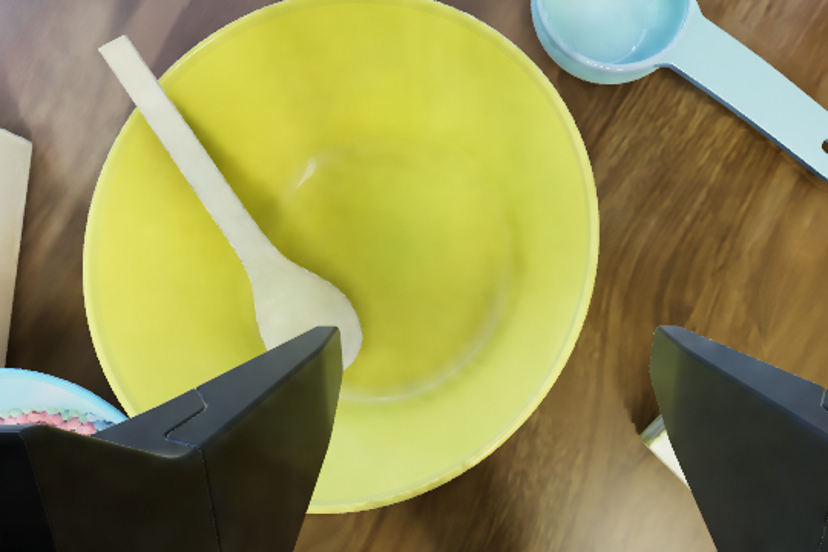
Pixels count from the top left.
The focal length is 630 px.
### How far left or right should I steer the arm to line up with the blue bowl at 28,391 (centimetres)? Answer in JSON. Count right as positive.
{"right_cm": -16.2}

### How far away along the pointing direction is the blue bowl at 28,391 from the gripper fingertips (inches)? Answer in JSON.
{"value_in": 3.5}

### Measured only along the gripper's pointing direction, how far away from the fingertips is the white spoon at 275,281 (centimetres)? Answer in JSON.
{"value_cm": 12.4}

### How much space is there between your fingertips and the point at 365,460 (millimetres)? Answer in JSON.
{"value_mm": 112}

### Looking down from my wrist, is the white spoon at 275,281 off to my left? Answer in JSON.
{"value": true}

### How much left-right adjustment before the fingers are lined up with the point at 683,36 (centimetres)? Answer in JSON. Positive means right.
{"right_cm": 7.6}

